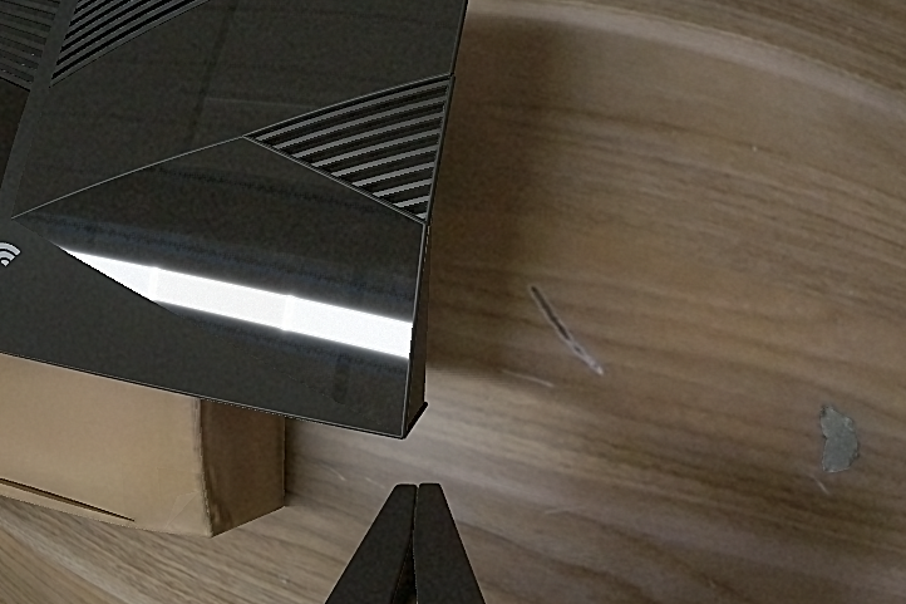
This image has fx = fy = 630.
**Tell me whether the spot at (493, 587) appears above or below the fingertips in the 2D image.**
In the 2D image, the spot at (493, 587) is below the fingertips.

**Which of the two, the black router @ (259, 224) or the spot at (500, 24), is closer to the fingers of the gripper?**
The black router @ (259, 224) is the nearer one.

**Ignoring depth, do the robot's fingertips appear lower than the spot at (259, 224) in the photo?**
Yes.

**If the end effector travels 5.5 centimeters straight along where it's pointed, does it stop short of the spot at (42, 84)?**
Yes

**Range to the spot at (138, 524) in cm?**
Looks like 17.8 centimeters.

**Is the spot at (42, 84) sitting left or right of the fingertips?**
I'm going with left.

